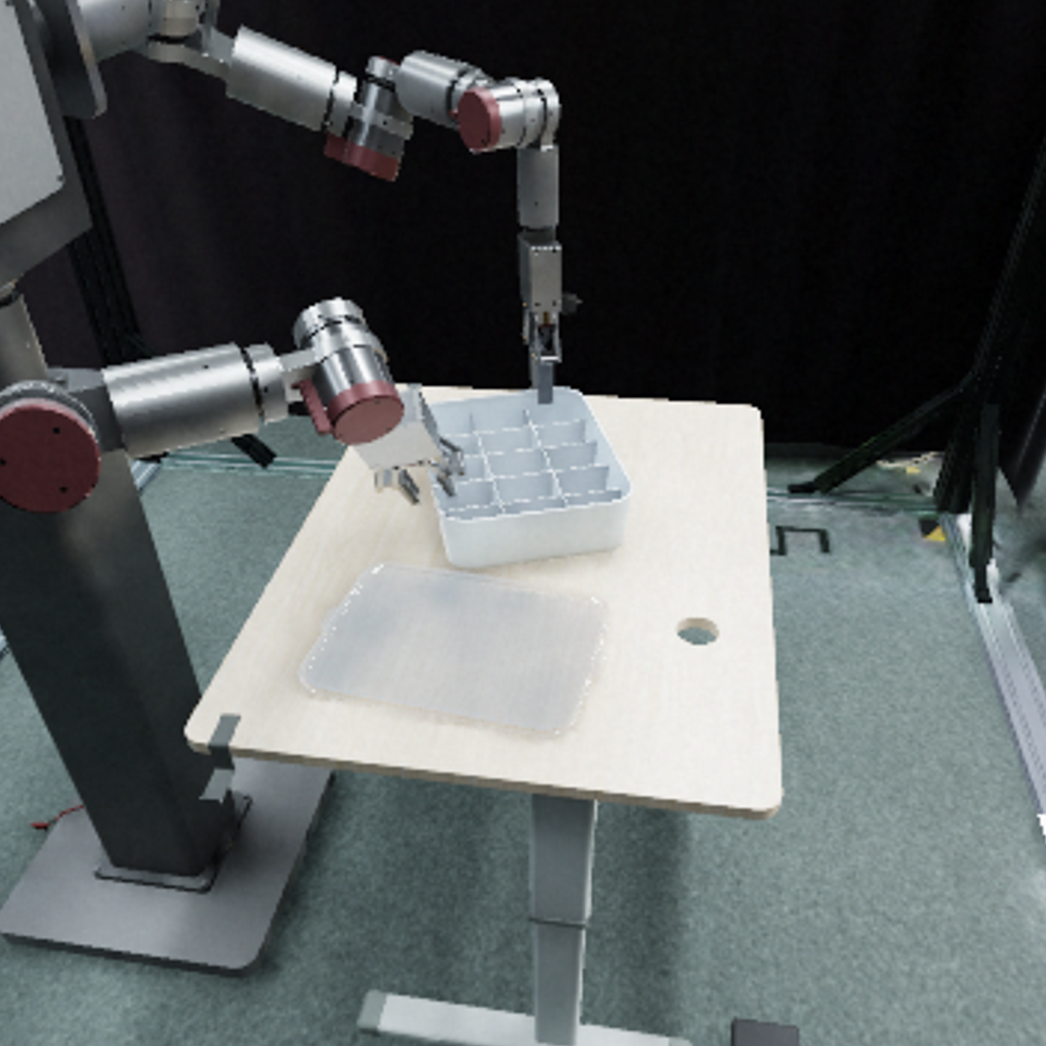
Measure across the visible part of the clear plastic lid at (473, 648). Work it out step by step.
True span ≈ 32.2 cm
Endpoints: (321, 623), (602, 670)
Span in the image = √((602 − 321)² + (670 − 623)²) = 285 px
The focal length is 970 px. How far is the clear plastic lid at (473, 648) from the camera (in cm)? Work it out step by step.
Depth = focal length × true span ÷ span in the image = 970 × 32.2 ÷ 285 = 109.6 cm
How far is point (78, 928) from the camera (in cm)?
145.9
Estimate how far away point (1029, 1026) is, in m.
1.348
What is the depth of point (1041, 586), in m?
2.094
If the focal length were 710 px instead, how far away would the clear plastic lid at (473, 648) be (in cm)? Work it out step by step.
Depth = focal length × true span ÷ span in the image = 710 × 32.2 ÷ 285 = 80.2 cm
